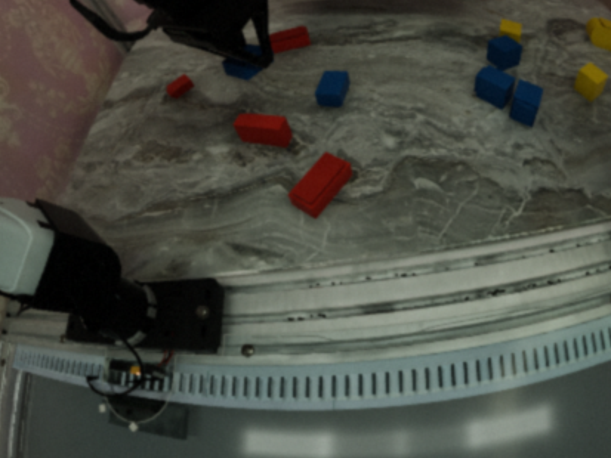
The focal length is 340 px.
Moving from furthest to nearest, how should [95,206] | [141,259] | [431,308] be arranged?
[95,206] > [141,259] > [431,308]

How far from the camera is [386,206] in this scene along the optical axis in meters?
0.333

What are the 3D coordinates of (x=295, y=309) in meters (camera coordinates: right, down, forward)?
(-0.008, 0.073, 0.305)

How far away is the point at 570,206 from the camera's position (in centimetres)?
28.3

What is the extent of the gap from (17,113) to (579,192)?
33.28 inches

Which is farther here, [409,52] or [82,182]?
[82,182]

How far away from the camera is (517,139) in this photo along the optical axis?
333mm

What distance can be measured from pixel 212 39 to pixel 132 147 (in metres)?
0.330

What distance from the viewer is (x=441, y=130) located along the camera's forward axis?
361 millimetres

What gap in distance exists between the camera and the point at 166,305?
309 mm

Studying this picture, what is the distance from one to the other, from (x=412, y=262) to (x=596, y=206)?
0.222 m

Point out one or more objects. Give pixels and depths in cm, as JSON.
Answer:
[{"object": "red toy brick", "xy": [246, 129], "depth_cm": 39.3}, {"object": "blue toy brick", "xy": [329, 87], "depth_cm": 39.9}]

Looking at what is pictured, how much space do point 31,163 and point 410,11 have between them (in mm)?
734

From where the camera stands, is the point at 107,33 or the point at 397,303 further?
the point at 397,303

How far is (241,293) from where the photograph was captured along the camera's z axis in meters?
0.334

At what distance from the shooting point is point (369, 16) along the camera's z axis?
50.8 centimetres

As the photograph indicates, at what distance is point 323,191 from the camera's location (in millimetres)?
332

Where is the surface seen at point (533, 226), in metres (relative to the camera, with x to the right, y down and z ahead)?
(0.223, -0.002, 0.286)
